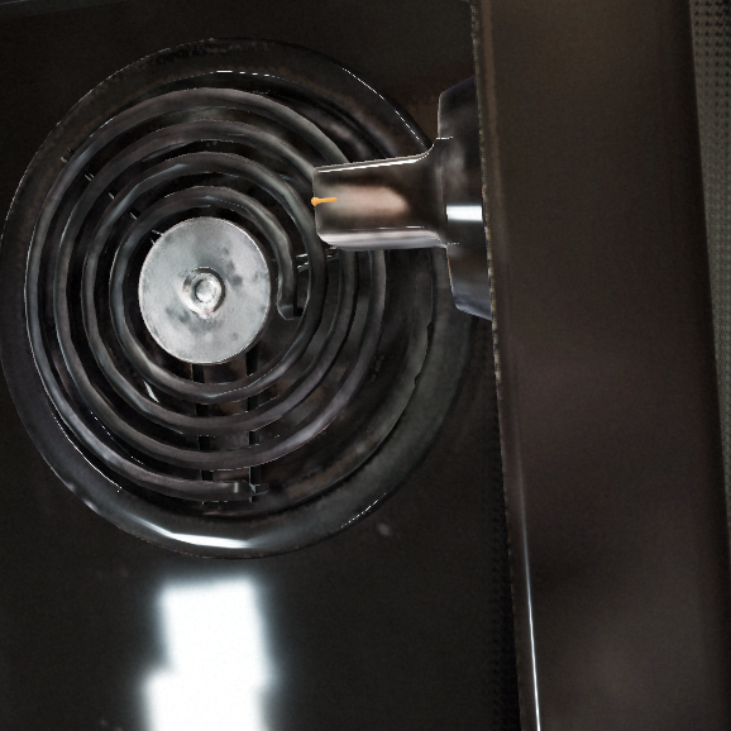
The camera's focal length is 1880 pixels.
**the depth at pixel (692, 10)? Reply in plain English.**
Roughly 13.6 in.

**i need the depth for pixel (431, 429)
Reply in plain English.**
Depth: 25.9 in.

**hey which is further back, pixel (407, 47) or pixel (708, 334)
Reply in plain English.**
Pixel (407, 47) lies farther out.

**Report the point-to-point distance between pixel (620, 447) and pixel (692, 10). Reply in plain English.**
~3.2 in

**Tell me how far into the scene pixel (266, 655) sits, measured from the camera. Reply in plain English.**
Depth: 26.9 in.

**From this vantage point, how far off is pixel (620, 447)? Reply in plain English.**
About 13.5 in.

